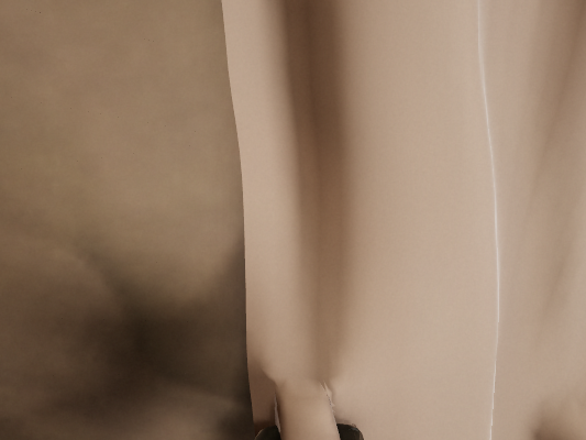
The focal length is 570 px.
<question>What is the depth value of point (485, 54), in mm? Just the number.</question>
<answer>82</answer>
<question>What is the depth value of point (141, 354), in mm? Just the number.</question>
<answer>111</answer>
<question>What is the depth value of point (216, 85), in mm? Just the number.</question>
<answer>89</answer>
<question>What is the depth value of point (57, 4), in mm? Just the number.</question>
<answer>80</answer>
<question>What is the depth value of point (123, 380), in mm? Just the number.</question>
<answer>113</answer>
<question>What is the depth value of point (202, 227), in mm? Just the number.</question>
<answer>100</answer>
